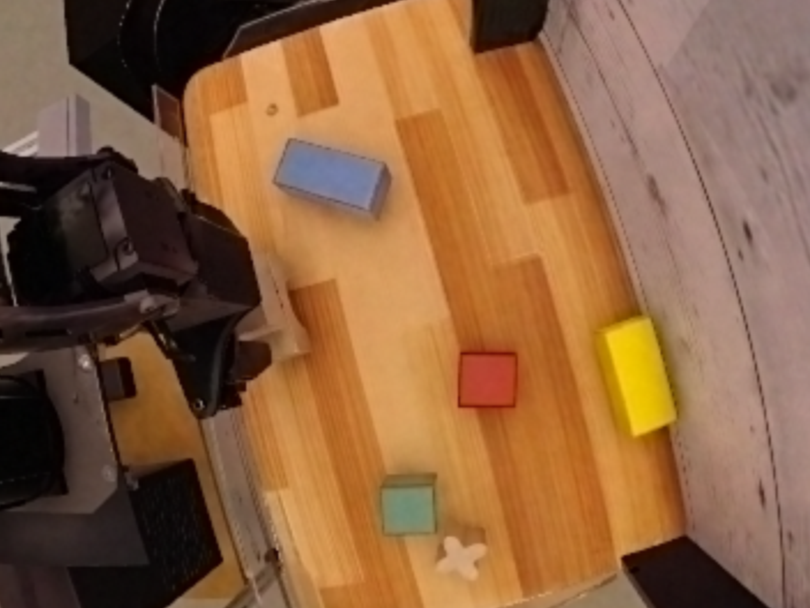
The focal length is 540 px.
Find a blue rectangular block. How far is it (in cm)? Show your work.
Position in the image: (325, 169)
Edges: (278, 161), (386, 194)
Size in pixels = √((386 − 278)² + (194 − 161)²) = 113 px
Actual size ≈ 6.5 cm
Distance from the camera = focal length × actual size / size in pixels = 540 × 6.5 / 113 = 31.1 cm
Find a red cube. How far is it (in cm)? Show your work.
Position in the image: (491, 385)
Edges: (457, 380), (517, 380)
Size in pixels = 517 − 457 = 60 px
Actual size ≈ 3.1 cm
Distance from the camera = focal length × actual size / size in pixels = 540 × 3.1 / 60 = 27.9 cm
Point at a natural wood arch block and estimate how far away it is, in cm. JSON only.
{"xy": [291, 337], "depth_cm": 28.7}
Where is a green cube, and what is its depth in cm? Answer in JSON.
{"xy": [419, 491], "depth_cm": 26.1}
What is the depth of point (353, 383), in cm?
30.6
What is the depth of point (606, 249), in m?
0.30
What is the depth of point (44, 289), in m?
0.12
